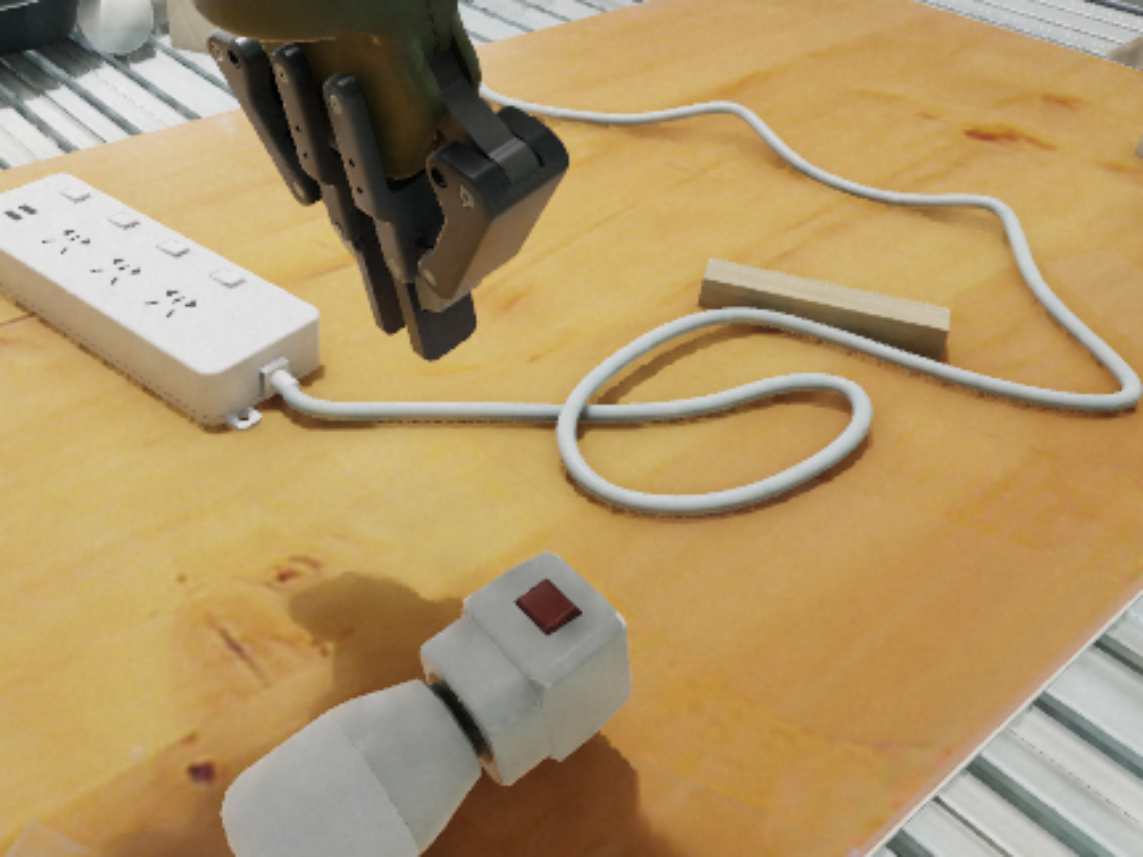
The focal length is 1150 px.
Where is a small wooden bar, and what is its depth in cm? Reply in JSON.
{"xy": [853, 316], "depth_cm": 57.6}
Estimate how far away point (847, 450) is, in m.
0.500
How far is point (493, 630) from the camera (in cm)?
33.8
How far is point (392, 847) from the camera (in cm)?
31.4
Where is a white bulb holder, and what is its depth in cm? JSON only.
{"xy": [533, 686], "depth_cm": 32.6}
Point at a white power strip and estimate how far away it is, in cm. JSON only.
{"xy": [239, 353], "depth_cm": 50.9}
